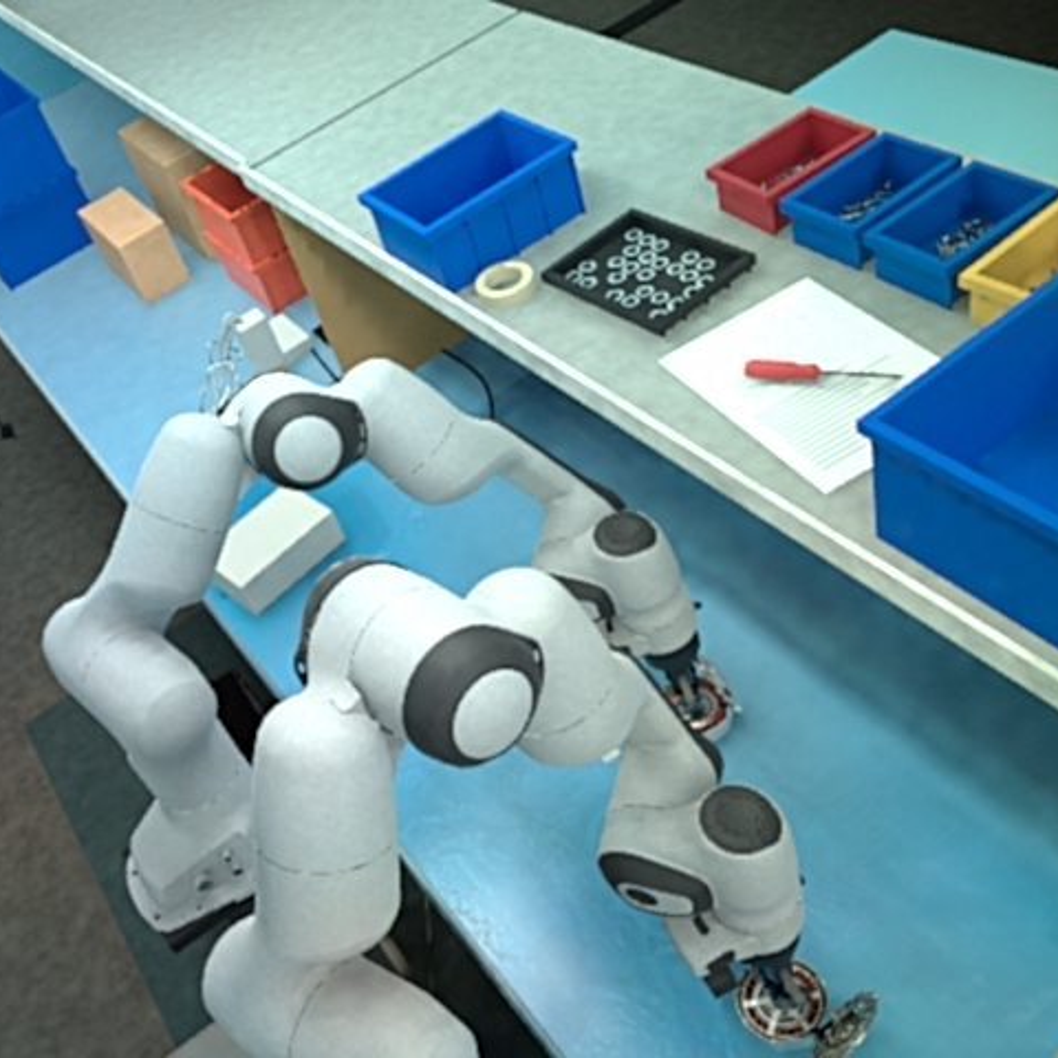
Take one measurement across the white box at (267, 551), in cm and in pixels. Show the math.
Physical size ~ 21.8 cm
Edge pixels: (223, 590), (322, 505)
Size in pixels = sqrt((322 - 223)**2 + (590 - 505)**2) = 130 px
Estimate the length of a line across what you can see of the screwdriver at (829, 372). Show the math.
Physical size ~ 16.3 cm
Edge pixels: (743, 367), (901, 377)
Size in pixels = sqrt((901 - 743)**2 + (377 - 367)**2) = 158 px
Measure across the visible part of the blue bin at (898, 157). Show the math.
Physical size ~ 17.8 cm
Edge pixels: (807, 248), (912, 141)
Size in pixels = sqrt((912 - 807)**2 + (248 - 141)**2) = 150 px
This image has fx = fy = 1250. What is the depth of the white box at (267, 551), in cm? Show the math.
Distance = focal length * physical size / size in pixels = 1250 * 21.8 / 130 = 209.6 cm
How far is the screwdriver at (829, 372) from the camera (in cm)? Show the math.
Distance = focal length * physical size / size in pixels = 1250 * 16.3 / 158 = 129.0 cm
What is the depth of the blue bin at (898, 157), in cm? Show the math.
Distance = focal length * physical size / size in pixels = 1250 * 17.8 / 150 = 148.3 cm
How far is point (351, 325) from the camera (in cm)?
226.1
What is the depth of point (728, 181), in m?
1.564
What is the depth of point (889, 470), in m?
1.100
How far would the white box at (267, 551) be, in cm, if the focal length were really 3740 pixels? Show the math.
Distance = focal length * physical size / size in pixels = 3740 * 21.8 / 130 = 627.2 cm
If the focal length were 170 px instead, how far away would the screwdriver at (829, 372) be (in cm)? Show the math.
Distance = focal length * physical size / size in pixels = 170 * 16.3 / 158 = 17.5 cm
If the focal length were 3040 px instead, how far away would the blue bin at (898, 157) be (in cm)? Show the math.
Distance = focal length * physical size / size in pixels = 3040 * 17.8 / 150 = 360.7 cm
